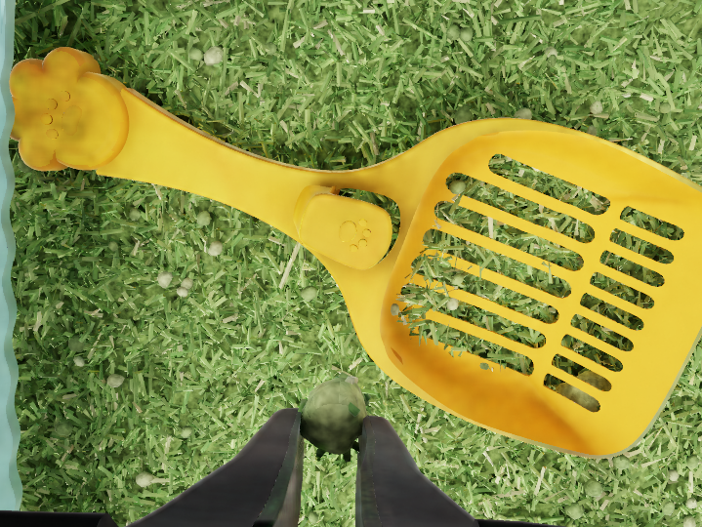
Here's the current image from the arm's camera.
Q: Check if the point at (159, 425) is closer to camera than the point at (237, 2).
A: no
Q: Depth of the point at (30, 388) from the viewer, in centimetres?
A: around 25.9cm
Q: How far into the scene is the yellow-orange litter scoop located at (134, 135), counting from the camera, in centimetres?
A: around 21.8cm
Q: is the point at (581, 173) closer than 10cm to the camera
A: no
